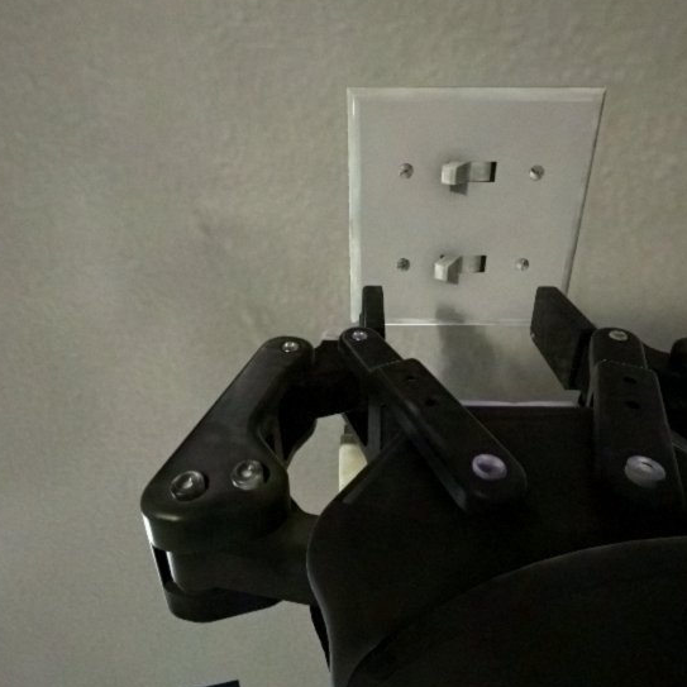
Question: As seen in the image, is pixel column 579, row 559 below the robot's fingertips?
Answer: yes

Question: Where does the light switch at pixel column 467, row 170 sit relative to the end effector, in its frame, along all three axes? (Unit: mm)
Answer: 11 to the right / 44 up / 52 forward

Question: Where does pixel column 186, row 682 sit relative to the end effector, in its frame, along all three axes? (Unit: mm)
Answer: 190 to the left / 385 down / 61 forward

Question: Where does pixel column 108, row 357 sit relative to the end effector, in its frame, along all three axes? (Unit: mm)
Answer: 182 to the left / 61 down / 58 forward

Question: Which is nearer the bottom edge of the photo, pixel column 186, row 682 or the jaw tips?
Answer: pixel column 186, row 682

